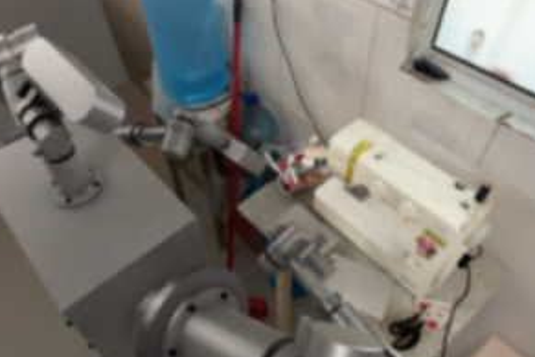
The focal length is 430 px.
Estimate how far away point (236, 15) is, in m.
1.34
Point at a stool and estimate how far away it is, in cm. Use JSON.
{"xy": [221, 240], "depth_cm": 192.9}
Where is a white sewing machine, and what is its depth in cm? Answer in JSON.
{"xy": [388, 212], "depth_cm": 109.5}
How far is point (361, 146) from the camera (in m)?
0.97
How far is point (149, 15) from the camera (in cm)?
125.6
